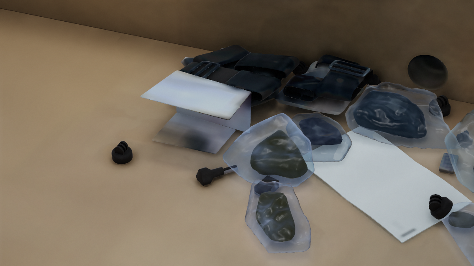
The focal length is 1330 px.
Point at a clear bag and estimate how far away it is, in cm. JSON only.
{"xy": [256, 153], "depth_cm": 159.1}
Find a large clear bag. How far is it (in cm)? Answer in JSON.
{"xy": [395, 125], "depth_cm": 163.1}
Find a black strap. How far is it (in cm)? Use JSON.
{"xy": [318, 82], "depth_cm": 167.8}
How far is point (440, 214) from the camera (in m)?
1.517
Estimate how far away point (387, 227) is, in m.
1.521
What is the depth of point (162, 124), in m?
1.693
